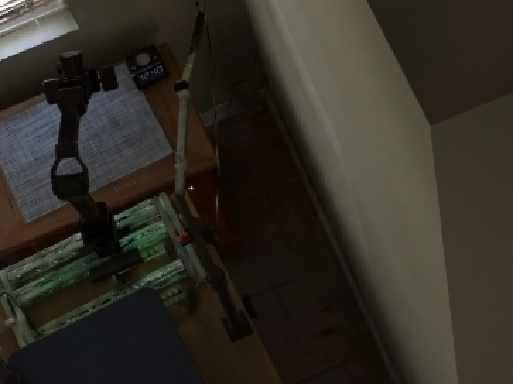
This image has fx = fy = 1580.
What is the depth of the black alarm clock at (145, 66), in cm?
427.0
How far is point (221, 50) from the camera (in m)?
4.733
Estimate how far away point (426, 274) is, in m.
2.872
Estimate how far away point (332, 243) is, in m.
4.717
